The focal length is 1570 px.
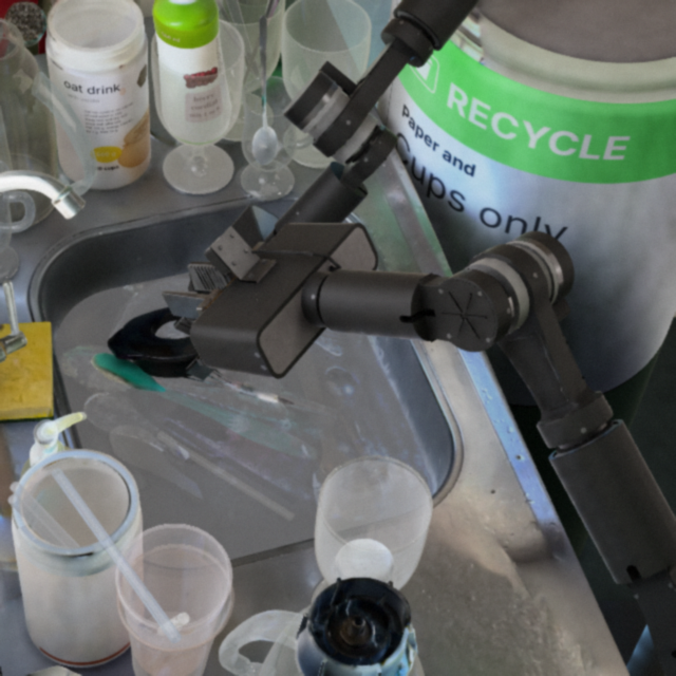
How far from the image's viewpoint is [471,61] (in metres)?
1.598

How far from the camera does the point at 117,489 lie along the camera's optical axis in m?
1.288

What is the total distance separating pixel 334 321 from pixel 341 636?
23.2cm

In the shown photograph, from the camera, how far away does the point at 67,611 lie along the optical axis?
1.261 metres

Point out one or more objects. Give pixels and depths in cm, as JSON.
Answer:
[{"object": "silver tap", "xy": [70, 205], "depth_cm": 134.1}, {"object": "cutlery", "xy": [263, 31], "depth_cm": 159.4}]

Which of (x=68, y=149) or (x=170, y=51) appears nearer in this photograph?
(x=170, y=51)

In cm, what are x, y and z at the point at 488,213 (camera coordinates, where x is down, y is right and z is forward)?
(-13.7, 16.6, 172.3)

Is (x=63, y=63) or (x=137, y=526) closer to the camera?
(x=137, y=526)

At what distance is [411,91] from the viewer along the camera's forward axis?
170.6 cm

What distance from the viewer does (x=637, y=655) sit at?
2.019 metres

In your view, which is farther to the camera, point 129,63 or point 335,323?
point 129,63

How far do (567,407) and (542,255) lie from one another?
0.110m

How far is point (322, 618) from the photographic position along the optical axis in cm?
116.7

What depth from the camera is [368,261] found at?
122.6 centimetres

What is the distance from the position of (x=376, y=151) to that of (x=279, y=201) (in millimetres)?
237

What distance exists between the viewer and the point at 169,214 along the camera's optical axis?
1.675 m

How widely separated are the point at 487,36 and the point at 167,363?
0.469m

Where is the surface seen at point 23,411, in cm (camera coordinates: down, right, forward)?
(7.0, -29.8, 148.5)
